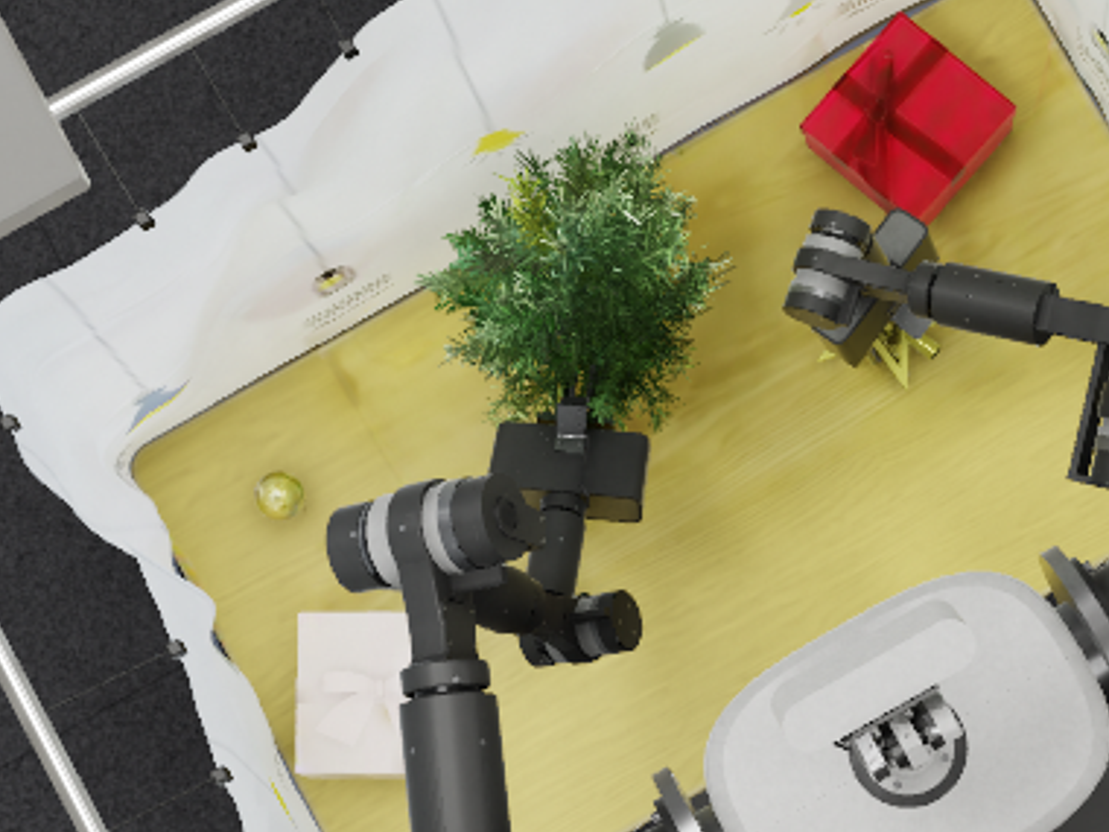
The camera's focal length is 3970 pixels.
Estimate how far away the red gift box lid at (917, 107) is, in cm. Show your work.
Actual size ≈ 15.6 cm
Opposite edges: (856, 177), (960, 60)
Size in the image = √((960 - 856)² + (177 - 60)²) = 157 px
Distance = focal length × actual size / size in the image = 3970 × 15.6 / 157 = 394.5 cm
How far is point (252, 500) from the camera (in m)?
3.995
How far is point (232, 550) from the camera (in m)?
3.986
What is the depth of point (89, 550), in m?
4.744
